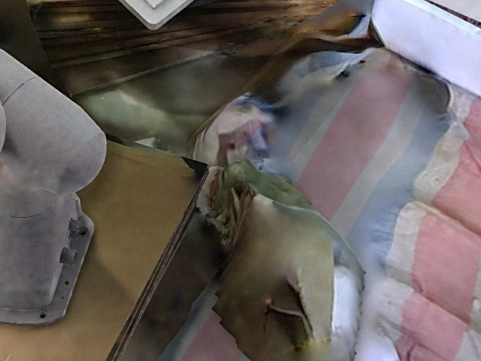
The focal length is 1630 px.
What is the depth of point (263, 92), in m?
2.546
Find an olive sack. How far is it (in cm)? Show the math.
Pixel: (310, 314)
Edge pixels: (220, 265), (356, 255)
Span in the image = sqrt((356 - 220)**2 + (265 - 255)**2) = 136 px
Actual span ~ 20.5 cm
Depth = focal length * actual span / span in the image = 1630 * 20.5 / 136 = 245.7 cm
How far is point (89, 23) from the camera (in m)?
2.533
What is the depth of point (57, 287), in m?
2.248
